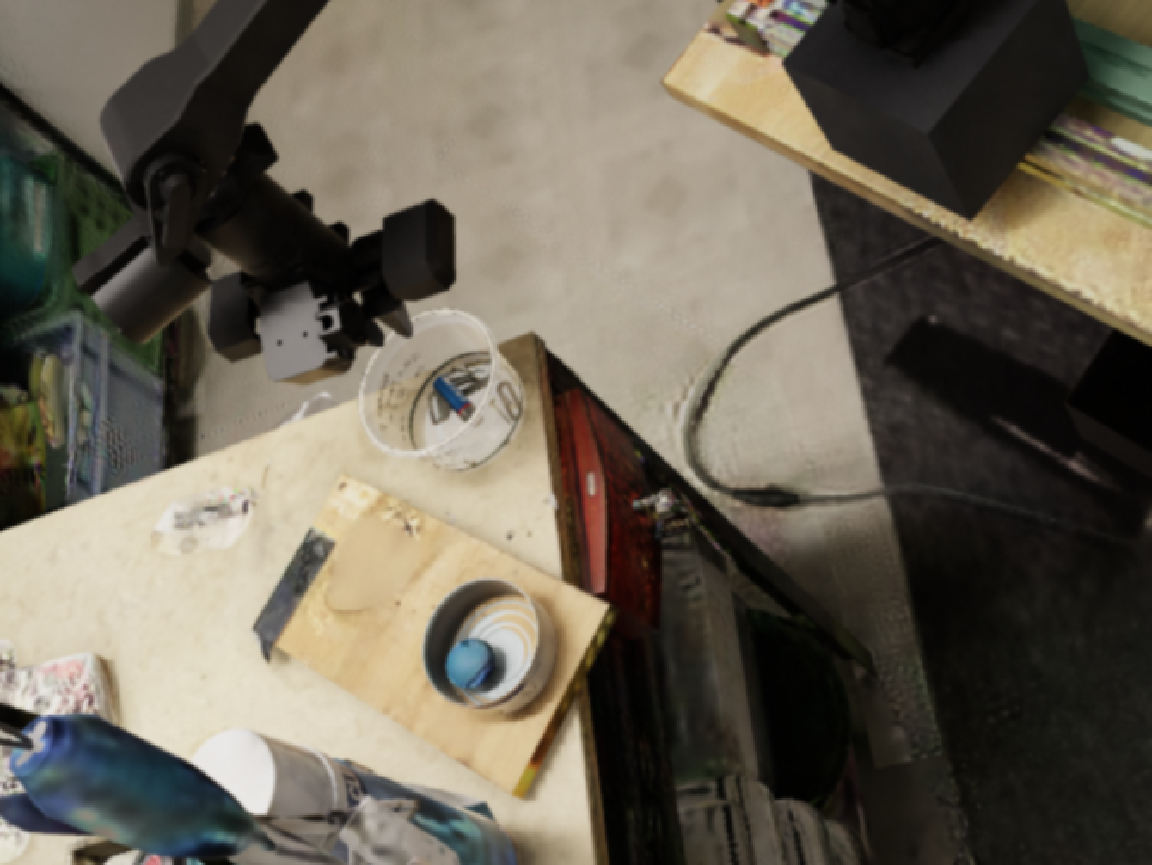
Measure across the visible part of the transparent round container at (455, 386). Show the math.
Actual size ~ 11.2 cm
Edges: (371, 440), (502, 357)
Size in pixels = sqrt((502 - 371)**2 + (440 - 357)**2) = 155 px
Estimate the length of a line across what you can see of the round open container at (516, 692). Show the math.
Actual size ~ 9.2 cm
Edges: (429, 617), (549, 676)
Size in pixels = sqrt((549 - 429)**2 + (676 - 617)**2) = 134 px
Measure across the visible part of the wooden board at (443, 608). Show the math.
Actual size ~ 13.7 cm
Edges: (386, 715), (480, 540)
Size in pixels = sqrt((480 - 386)**2 + (715 - 540)**2) = 199 px
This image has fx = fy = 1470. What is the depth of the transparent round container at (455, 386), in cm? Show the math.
Distance = focal length * actual size / size in pixels = 1470 * 11.2 / 155 = 106.2 cm
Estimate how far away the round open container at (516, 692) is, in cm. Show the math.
Distance = focal length * actual size / size in pixels = 1470 * 9.2 / 134 = 100.9 cm
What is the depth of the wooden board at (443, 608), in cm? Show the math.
Distance = focal length * actual size / size in pixels = 1470 * 13.7 / 199 = 101.2 cm
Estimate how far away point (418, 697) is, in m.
1.005
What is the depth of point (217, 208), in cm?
87.7
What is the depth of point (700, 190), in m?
2.245
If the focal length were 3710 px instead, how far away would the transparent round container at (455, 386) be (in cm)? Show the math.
Distance = focal length * actual size / size in pixels = 3710 * 11.2 / 155 = 268.1 cm
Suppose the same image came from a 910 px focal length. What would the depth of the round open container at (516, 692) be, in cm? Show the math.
Distance = focal length * actual size / size in pixels = 910 * 9.2 / 134 = 62.5 cm
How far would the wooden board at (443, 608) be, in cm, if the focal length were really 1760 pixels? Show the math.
Distance = focal length * actual size / size in pixels = 1760 * 13.7 / 199 = 121.2 cm
